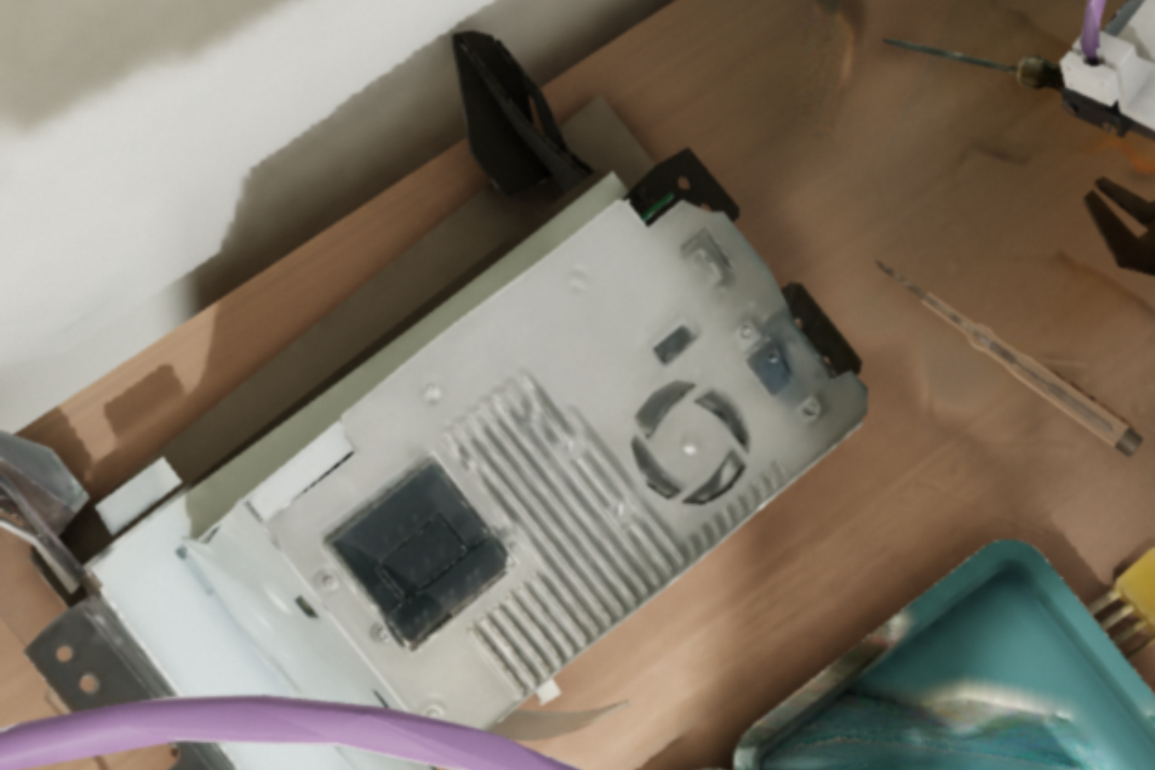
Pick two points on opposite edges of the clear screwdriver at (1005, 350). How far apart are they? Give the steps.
Actual size: about 12.3 cm
Endpoints: (886, 264), (1138, 446)
Size in the image = sqrt((1138 - 886)^2 + (446 - 264)^2) = 311 px
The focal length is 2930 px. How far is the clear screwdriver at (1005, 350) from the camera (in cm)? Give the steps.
Depth = focal length * actual size / size in the image = 2930 * 12.3 / 311 = 115.9 cm
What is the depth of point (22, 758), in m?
0.376
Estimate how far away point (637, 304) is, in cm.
95.3
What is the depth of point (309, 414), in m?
1.071
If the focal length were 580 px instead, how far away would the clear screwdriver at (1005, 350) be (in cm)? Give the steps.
Depth = focal length * actual size / size in the image = 580 * 12.3 / 311 = 22.9 cm
